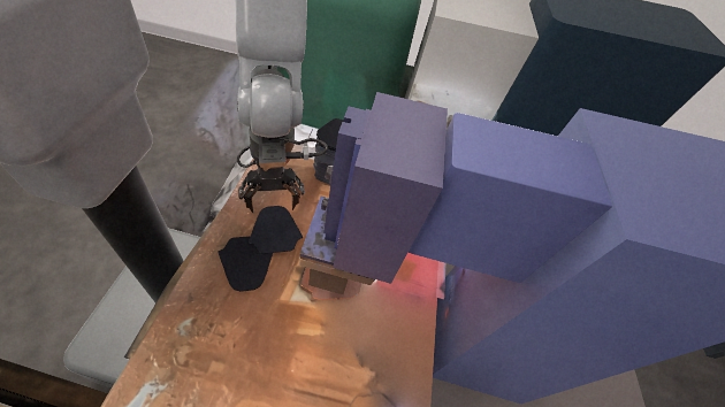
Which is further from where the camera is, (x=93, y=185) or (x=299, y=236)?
(x=299, y=236)

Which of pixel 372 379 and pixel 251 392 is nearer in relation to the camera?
pixel 251 392

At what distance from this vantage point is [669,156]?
1.319 ft

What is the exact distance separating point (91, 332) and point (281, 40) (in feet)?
4.04

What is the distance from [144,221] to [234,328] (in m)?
0.35

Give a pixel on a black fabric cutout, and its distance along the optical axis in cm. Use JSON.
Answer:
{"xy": [234, 260], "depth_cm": 68.1}

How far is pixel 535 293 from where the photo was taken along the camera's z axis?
43.2cm

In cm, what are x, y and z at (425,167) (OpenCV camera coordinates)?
(6.2, -3.8, 35.9)

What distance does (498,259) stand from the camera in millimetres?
441

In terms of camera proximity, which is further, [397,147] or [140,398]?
[140,398]

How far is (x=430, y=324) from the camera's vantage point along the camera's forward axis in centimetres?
68.1

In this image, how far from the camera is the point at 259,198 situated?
0.79 metres

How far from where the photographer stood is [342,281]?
58.8cm

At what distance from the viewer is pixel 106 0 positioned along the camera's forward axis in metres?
0.46

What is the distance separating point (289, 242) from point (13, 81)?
49.2cm

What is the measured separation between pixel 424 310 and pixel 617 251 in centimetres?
41.4

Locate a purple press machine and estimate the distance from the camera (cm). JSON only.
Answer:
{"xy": [386, 159], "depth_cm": 35.7}

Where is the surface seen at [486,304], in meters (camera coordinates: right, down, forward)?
(0.186, 0.153, 0.558)

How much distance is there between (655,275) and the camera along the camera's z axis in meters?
0.35
